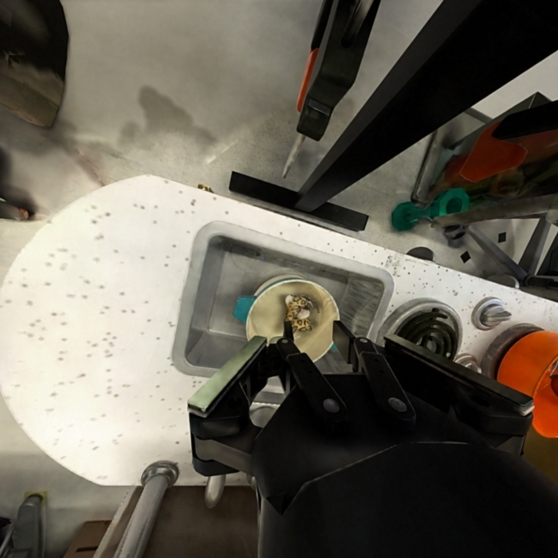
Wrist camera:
Depth to the surface at (421, 72), please.
16.2 cm, roughly.
Depth to the surface at (539, 148), please.
45.6 cm, roughly.
Depth to the tap lever at (214, 495), please.
17.2 cm, roughly.
